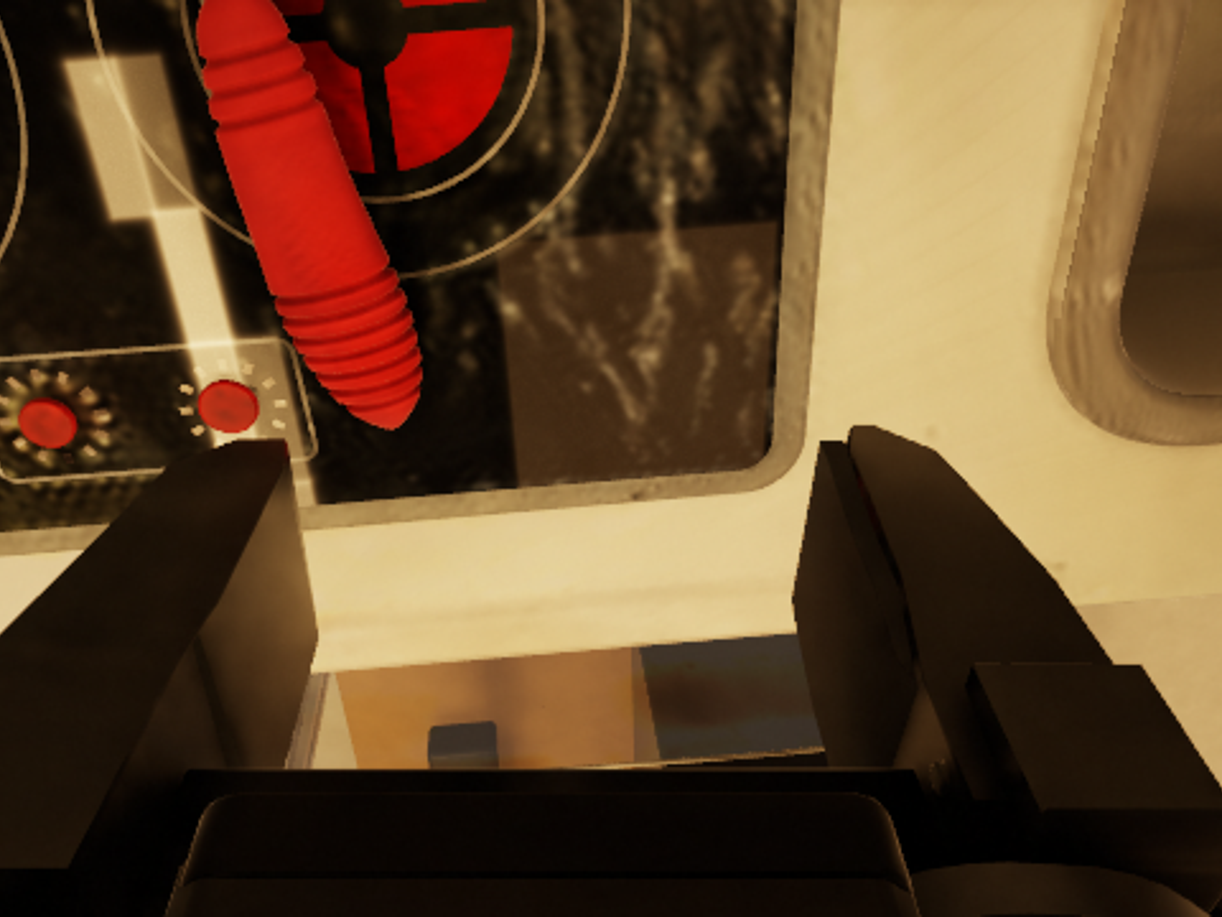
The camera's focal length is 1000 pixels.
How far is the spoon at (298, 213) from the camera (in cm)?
17.2
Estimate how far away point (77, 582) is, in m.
0.082
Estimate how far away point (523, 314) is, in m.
0.199
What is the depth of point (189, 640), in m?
0.075
